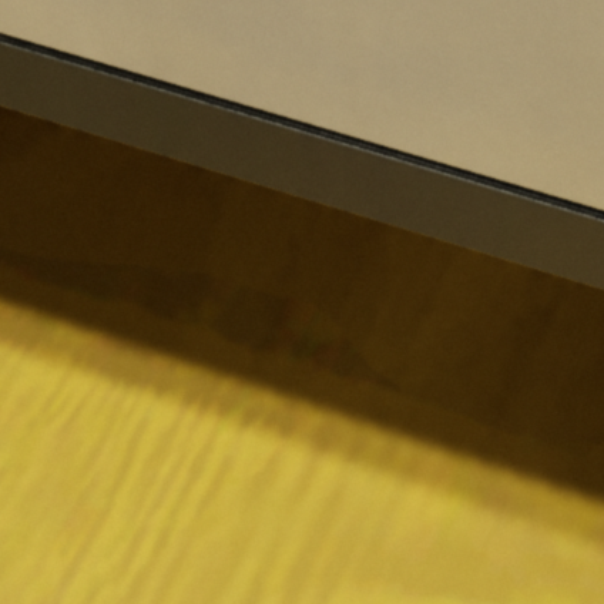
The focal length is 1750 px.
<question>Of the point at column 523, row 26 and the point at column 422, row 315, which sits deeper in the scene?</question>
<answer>The point at column 422, row 315</answer>
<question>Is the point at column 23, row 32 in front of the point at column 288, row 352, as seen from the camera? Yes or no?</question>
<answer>Yes</answer>
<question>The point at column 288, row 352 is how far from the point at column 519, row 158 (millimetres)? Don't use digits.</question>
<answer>One hundred sixty millimetres</answer>
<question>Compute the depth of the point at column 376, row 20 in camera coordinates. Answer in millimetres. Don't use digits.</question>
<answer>Two hundred twenty-seven millimetres</answer>
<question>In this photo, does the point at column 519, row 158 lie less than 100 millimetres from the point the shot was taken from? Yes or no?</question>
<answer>No</answer>
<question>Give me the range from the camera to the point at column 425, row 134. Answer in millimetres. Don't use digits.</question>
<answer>Two hundred forty-two millimetres</answer>
